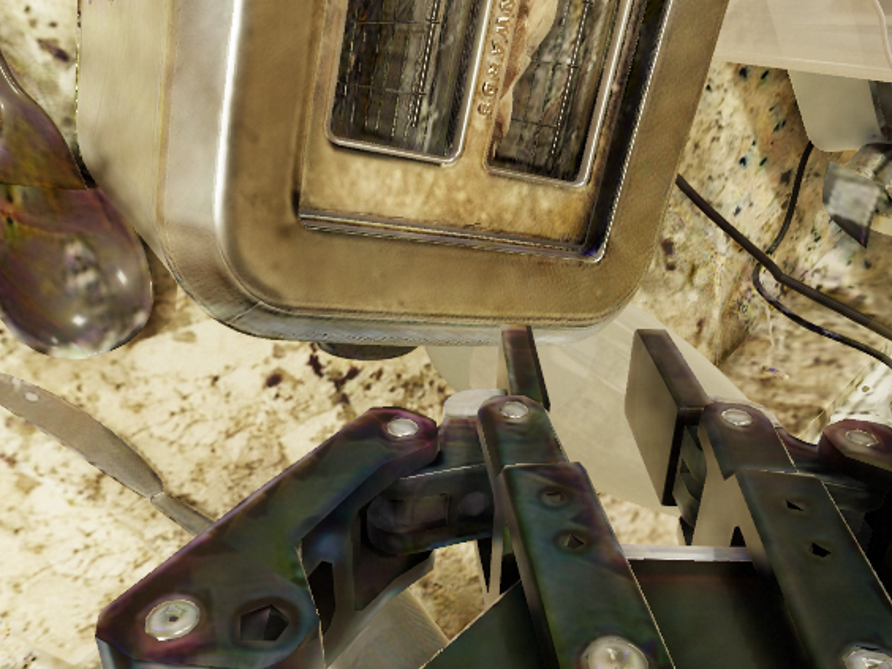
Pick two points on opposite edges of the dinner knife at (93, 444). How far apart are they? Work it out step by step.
Physical size ~ 2.1 cm
Endpoints: (84, 459), (106, 427)
Apparent size = sqrt((106 - 84)**2 + (459 - 427)**2) = 39 px
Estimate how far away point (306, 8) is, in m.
0.187
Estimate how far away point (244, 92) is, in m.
0.185
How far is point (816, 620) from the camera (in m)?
0.079
